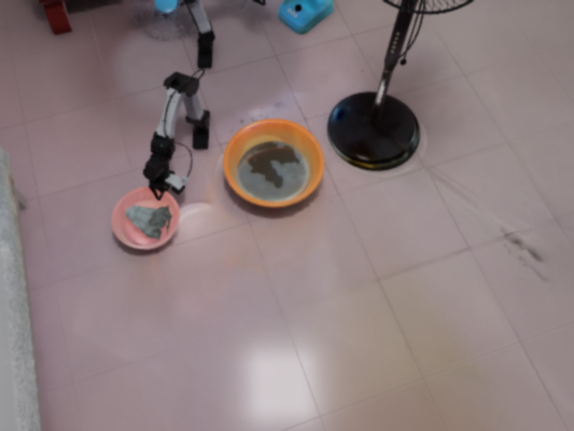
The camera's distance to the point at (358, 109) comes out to 2.5 meters.
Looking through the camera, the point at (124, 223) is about 2.3 meters away.
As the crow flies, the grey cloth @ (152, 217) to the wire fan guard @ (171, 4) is 1.1 meters.
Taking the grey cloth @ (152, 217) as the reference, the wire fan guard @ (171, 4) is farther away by 0.4 meters.
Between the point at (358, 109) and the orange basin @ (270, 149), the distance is 0.4 meters.
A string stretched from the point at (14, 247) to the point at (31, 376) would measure 0.4 meters.
